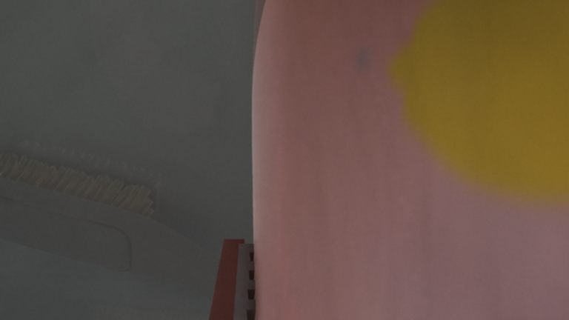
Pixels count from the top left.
### From this vantage point, how far off is the point at [520, 14]?
~63 millimeters.

### Tell me the distance from the viewpoint to the point at [308, 85].
~82 millimeters.

### The point at [384, 63] and the point at [520, 14]: distance?
~16 millimeters.

### Any idea how far the point at [296, 294] is from the point at [343, 256]?
~10 millimeters.

### In the actual world, the point at [308, 85] is how far from the point at [357, 267]?
~29 millimeters.

### What's the distance from my viewpoint to the point at [343, 256]?
~67 millimeters.

